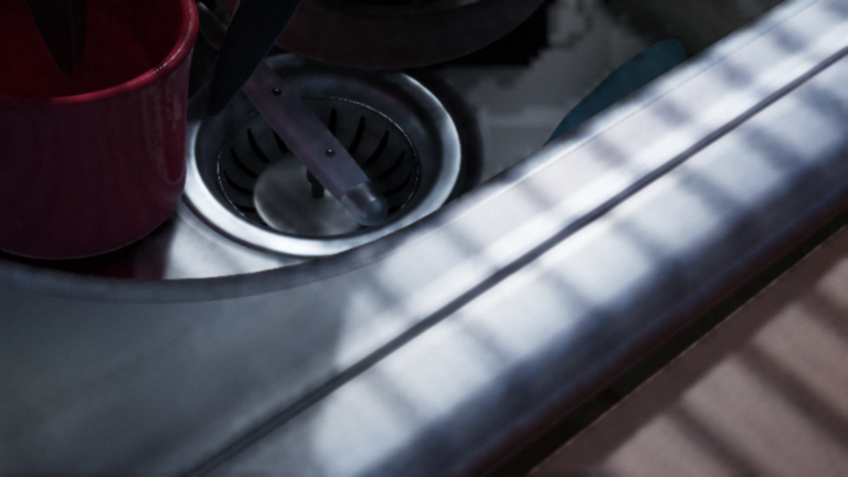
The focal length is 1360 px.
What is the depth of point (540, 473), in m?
0.215
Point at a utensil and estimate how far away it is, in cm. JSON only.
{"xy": [265, 83], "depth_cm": 53.0}
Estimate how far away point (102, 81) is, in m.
0.504
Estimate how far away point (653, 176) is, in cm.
24.5
